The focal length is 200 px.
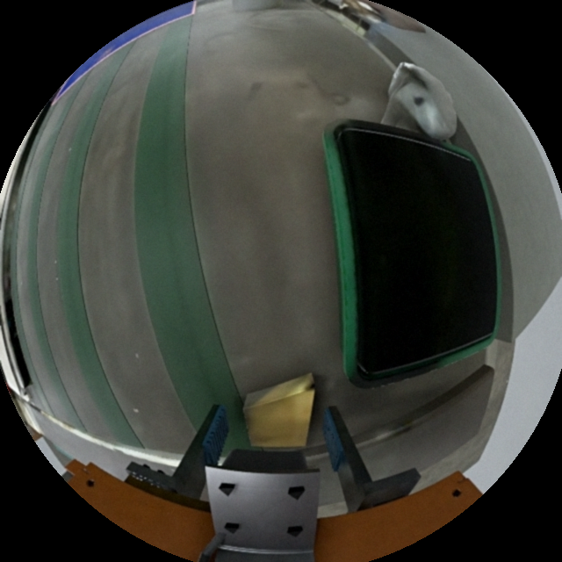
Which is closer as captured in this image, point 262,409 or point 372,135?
point 372,135

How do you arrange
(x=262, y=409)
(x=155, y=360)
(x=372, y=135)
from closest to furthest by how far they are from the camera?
(x=372, y=135)
(x=262, y=409)
(x=155, y=360)

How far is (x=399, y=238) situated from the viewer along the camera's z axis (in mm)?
95

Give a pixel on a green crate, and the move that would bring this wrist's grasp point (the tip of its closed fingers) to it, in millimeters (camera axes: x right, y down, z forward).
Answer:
[440,204], offset (106, -146, -22)

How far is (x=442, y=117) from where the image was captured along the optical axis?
0.093 m

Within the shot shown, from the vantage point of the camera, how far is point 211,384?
0.134 metres

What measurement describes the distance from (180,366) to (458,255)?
0.213 meters

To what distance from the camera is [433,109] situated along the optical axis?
87 mm

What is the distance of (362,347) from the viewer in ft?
0.330

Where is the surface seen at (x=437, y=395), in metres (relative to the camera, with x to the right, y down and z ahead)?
(0.155, 0.113, 0.135)

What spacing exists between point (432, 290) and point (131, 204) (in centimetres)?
23.2

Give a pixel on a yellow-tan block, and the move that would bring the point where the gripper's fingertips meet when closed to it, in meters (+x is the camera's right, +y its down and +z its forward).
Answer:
(284, 417), offset (0.007, -0.005, -0.002)

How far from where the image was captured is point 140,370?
135mm

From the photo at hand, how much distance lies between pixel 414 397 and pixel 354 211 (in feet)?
0.556

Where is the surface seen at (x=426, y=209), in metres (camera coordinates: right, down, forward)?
(0.087, -0.043, 0.095)

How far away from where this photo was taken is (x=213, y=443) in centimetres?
8.4

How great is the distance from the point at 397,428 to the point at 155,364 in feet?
0.701

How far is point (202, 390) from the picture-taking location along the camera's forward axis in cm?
13.4
